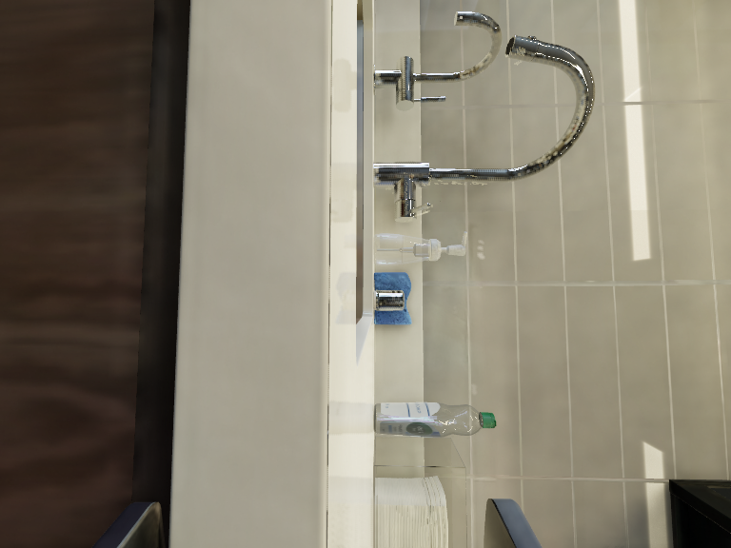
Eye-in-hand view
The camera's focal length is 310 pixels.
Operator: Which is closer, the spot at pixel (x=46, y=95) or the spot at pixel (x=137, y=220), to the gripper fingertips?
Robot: spot at pixel (x=137, y=220)
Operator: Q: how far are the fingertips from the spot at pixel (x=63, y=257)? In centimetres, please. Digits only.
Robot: 10.8
